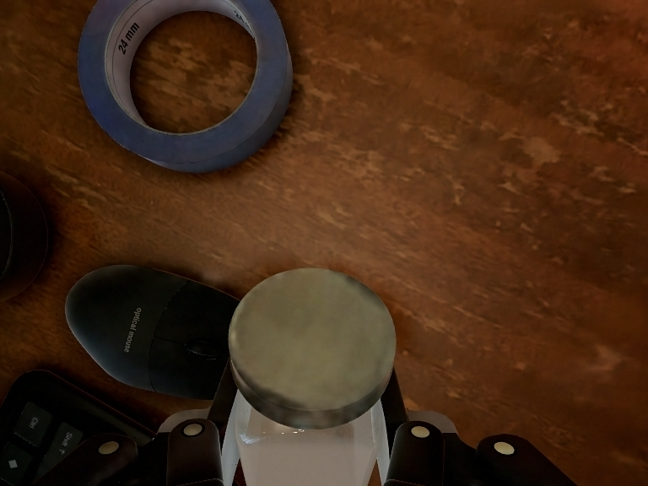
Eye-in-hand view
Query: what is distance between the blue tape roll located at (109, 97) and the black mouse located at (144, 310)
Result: 0.112m.
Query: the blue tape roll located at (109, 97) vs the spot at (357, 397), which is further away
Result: The blue tape roll located at (109, 97).
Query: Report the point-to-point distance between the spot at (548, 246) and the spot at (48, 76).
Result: 0.300m.
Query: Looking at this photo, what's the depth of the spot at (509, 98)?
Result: 0.274m.
